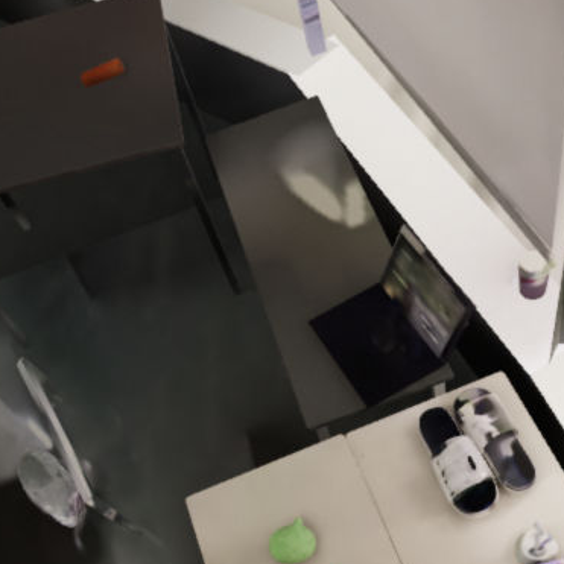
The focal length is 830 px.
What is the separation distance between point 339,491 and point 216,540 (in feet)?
0.975

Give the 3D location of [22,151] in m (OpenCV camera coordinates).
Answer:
(-0.796, -0.393, 2.653)

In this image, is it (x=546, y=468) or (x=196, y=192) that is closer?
(x=546, y=468)

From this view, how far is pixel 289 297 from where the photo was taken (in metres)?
2.359

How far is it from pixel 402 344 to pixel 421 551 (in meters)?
0.622

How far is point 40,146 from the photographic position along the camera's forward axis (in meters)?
2.649

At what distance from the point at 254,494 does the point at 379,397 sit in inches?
16.98

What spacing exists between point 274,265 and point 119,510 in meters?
1.058

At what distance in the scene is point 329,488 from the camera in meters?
1.830

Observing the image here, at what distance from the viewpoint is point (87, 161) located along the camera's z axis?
8.454 feet

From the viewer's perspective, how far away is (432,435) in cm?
182.2

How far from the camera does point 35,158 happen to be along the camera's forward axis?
2625 millimetres

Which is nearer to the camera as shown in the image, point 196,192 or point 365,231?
point 365,231

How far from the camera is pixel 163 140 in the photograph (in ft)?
8.414

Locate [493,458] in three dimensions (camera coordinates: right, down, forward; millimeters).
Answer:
(459, 381, 1760)

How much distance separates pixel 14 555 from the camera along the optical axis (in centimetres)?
278.9

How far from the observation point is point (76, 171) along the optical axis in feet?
8.454

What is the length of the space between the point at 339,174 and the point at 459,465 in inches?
45.40

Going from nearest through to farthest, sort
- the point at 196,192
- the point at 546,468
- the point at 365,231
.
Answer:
the point at 546,468 → the point at 365,231 → the point at 196,192

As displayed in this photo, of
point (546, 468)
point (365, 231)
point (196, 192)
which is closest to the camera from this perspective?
point (546, 468)

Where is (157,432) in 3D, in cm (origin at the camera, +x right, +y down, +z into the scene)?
(-44.9, 54.3, 296.7)

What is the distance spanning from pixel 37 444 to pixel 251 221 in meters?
1.225
